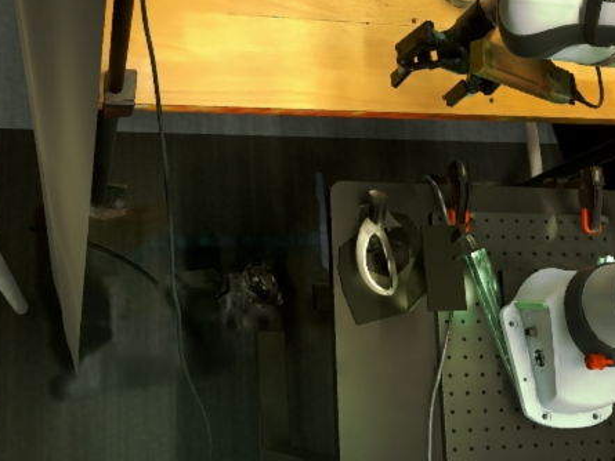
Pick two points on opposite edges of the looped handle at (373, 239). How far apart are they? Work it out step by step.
True size ≈ 12.1 cm
Edges: (369, 209), (380, 293)
Apparent size = √((380 - 369)² + (293 - 209)²) = 85 px
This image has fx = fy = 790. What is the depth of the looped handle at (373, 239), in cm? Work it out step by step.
Distance = focal length · true size / apparent size = 790 · 12.1 / 85 = 112.5 cm
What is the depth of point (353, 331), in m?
1.12
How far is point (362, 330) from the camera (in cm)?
112.5
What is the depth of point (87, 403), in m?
1.81
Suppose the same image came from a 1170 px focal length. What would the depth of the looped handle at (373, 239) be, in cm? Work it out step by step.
Distance = focal length · true size / apparent size = 1170 · 12.1 / 85 = 166.6 cm
